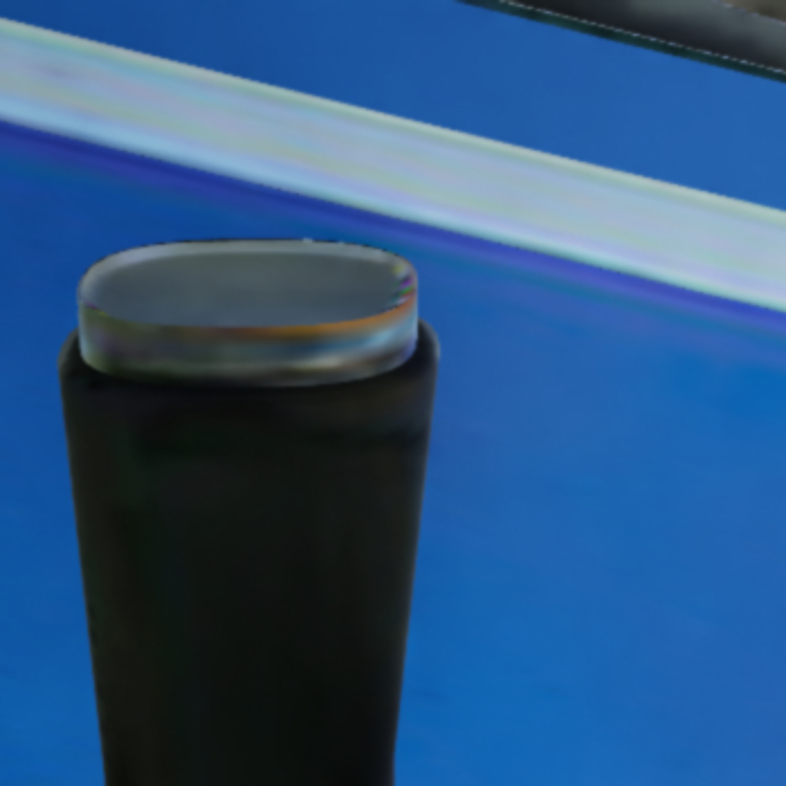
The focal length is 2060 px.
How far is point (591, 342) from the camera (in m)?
0.253
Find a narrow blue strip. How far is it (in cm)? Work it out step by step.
Position in the image: (726, 131)
Edge pixels: (561, 156), (590, 36)
Apparent size = sqrt((590 - 561)**2 + (156 - 36)**2) = 123 px
Real size ~ 1.4 cm
Depth = focal length * real size / apparent size = 2060 * 1.4 / 123 = 23.4 cm
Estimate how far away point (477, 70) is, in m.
0.242
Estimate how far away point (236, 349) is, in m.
0.169
